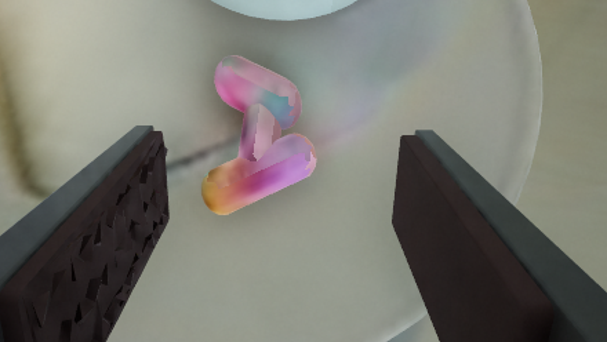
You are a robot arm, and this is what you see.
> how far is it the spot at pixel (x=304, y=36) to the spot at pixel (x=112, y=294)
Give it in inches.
Roughly 3.8 in.
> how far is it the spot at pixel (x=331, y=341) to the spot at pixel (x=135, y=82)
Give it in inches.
Roughly 3.4 in.
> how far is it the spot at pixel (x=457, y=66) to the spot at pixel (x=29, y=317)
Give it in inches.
Roughly 4.9 in.
